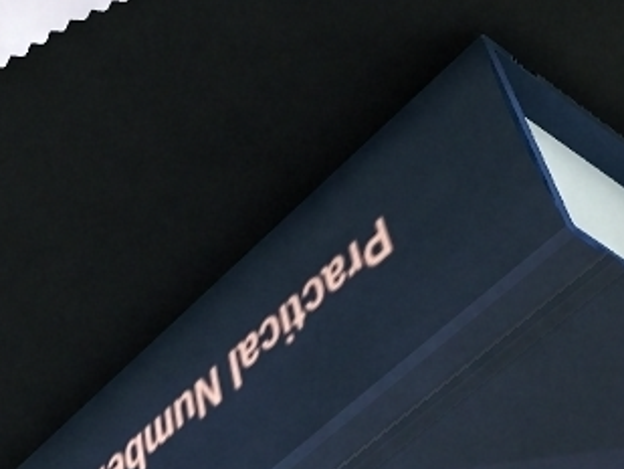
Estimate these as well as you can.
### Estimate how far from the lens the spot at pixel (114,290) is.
242mm.

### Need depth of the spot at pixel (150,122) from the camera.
222mm.

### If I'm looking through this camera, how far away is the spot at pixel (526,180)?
197mm.

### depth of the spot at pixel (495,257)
196mm.

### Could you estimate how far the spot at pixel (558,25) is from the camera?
223mm.

